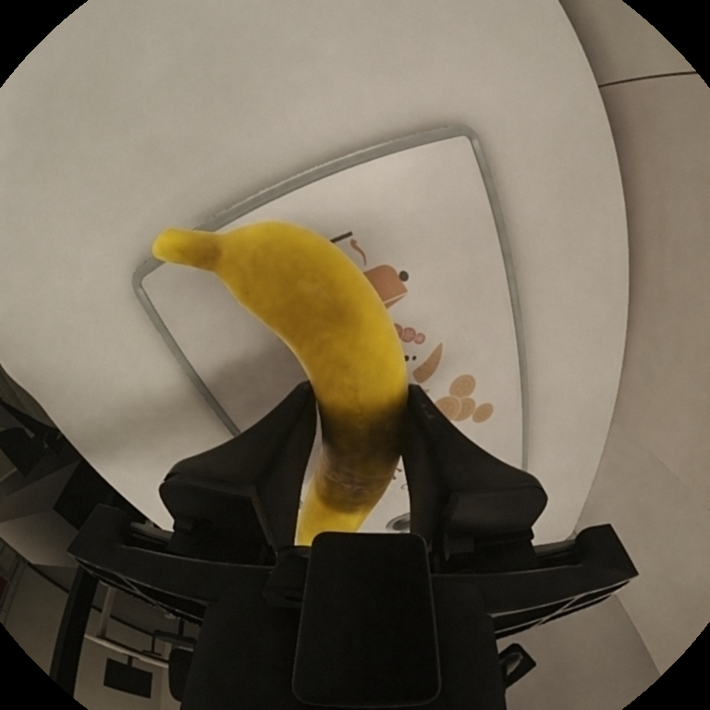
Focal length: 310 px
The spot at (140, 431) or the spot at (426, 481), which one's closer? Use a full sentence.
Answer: Weighing the spot at (426, 481) against the spot at (140, 431) for camera distance, the nearer is the spot at (426, 481).
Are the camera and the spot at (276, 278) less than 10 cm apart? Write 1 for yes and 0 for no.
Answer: 1
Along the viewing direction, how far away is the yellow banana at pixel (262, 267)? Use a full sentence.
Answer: The distance from the camera to the yellow banana at pixel (262, 267) comes out to 7.6 cm.
